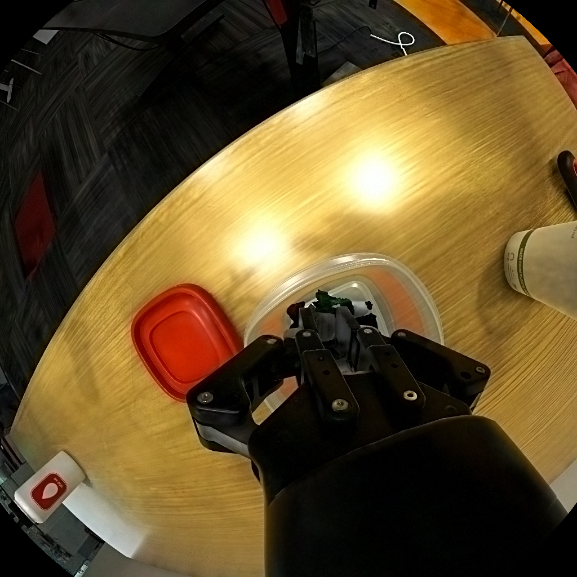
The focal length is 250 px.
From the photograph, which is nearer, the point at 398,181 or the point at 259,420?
the point at 398,181

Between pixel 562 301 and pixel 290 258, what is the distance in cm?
22.6

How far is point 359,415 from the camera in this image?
0.074 m

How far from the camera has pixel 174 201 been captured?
0.670 feet

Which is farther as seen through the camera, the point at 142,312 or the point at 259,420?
the point at 259,420

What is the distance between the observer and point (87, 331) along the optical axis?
9.61 inches

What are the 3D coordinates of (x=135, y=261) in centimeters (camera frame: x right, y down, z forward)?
(-15.6, -2.8, 21.8)

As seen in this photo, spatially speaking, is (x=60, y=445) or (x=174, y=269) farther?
(x=60, y=445)

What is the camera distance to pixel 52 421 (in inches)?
12.39

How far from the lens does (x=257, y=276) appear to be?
20.7cm

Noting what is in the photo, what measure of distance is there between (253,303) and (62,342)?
1.060 ft

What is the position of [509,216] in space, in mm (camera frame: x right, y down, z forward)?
(219, -71, 169)

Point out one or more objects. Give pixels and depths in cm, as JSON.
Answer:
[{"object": "white bottle", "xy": [75, 470], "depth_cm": 31.3}]

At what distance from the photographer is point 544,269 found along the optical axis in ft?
0.383

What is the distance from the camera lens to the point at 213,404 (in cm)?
7.5

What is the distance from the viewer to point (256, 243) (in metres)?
0.202

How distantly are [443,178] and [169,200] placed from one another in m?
0.251

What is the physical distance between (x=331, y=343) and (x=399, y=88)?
9.46 inches
